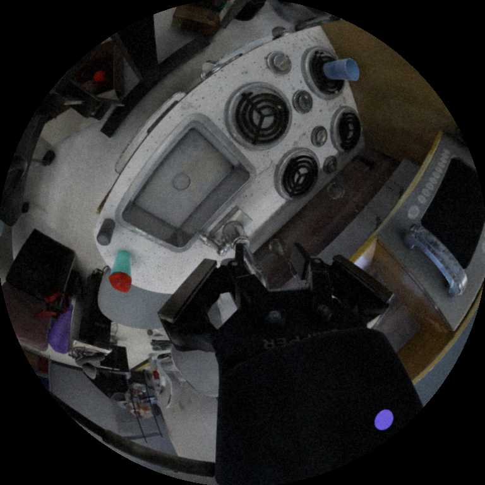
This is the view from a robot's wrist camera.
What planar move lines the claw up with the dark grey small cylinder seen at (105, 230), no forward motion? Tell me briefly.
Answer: Approximately 10.1in left and 0.2in up.
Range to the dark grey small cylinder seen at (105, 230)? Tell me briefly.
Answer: 8.6in, roughly.
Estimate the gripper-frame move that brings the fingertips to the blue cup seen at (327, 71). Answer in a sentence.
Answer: The fingertips will meet the blue cup seen at (327, 71) after a gripper-frame move of 5.6in right, 12.1in up and 5.6in forward.
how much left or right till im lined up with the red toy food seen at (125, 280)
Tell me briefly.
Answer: Roughly 9.5in left for the red toy food seen at (125, 280).
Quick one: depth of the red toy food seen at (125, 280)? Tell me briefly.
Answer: About 10.1in from the camera.
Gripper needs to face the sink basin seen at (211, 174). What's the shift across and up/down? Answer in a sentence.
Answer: The offset is 3.6in left and 2.7in up.
